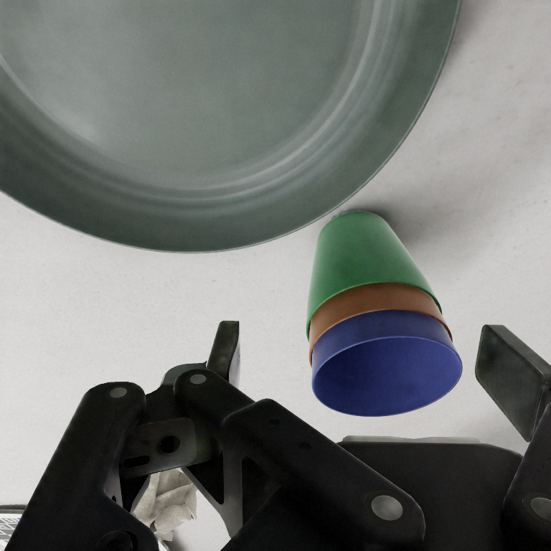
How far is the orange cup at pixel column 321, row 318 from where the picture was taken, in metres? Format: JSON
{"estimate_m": 0.235}
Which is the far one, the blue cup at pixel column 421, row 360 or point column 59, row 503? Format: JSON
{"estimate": "blue cup at pixel column 421, row 360"}
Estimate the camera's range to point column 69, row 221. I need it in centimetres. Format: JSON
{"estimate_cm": 25.4}
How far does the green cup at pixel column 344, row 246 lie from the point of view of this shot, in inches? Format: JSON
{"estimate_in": 10.2}
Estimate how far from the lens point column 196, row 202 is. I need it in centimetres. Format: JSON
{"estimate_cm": 27.3}
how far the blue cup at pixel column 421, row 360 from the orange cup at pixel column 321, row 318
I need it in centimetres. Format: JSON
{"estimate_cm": 7.3}
